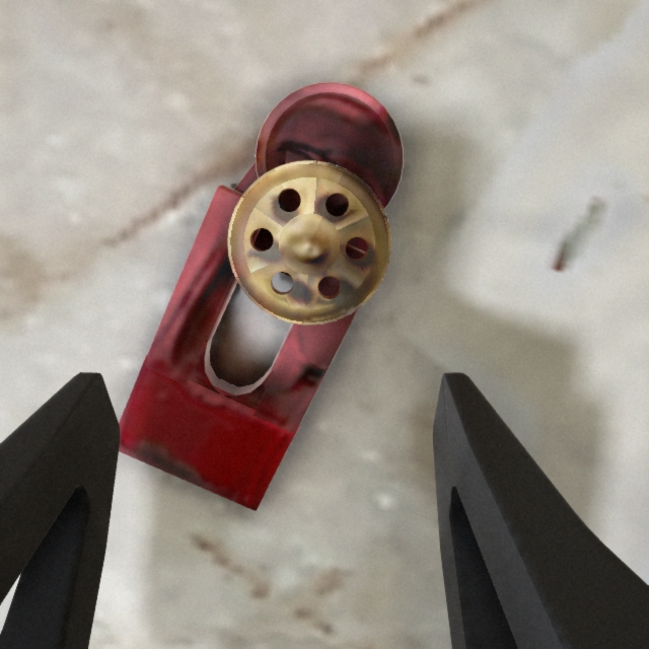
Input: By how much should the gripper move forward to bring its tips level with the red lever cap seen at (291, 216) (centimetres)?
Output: 3.8 centimetres
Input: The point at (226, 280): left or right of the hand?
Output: Left
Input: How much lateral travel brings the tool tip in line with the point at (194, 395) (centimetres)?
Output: Left 2.1 centimetres
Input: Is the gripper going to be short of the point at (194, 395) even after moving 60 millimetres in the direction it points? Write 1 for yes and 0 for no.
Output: 0
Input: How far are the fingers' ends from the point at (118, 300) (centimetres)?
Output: 7.0 centimetres
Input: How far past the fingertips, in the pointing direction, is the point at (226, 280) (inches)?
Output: 1.7 inches
